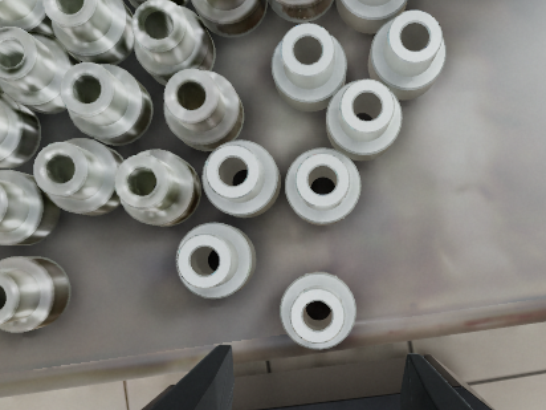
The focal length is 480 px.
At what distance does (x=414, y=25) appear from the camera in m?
0.17

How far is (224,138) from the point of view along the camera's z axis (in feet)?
0.63

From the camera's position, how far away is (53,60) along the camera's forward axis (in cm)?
19.8

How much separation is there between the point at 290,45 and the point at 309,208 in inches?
2.33

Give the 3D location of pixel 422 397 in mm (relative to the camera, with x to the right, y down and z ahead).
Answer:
(28, 36, 85)

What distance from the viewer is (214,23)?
7.71 inches

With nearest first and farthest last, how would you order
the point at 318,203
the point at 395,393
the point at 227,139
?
the point at 318,203 < the point at 227,139 < the point at 395,393

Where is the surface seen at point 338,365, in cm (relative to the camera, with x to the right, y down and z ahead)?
(12.1, 29.4, 84.7)

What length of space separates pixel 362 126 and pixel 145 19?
0.287ft

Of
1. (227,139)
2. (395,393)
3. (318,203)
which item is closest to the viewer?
(318,203)

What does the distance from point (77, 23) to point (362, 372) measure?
0.72m

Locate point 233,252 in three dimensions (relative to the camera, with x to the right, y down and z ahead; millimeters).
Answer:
(-14, 18, 176)

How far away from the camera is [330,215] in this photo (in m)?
0.18

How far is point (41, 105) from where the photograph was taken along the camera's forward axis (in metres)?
0.20

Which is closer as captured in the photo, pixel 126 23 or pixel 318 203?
pixel 318 203

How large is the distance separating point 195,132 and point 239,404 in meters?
0.60

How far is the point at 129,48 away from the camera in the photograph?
0.21 meters

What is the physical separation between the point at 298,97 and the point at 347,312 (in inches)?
3.33

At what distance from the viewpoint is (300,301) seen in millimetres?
166

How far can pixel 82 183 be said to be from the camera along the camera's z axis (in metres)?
0.18

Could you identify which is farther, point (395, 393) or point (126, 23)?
point (395, 393)

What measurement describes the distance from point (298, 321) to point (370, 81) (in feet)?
0.29
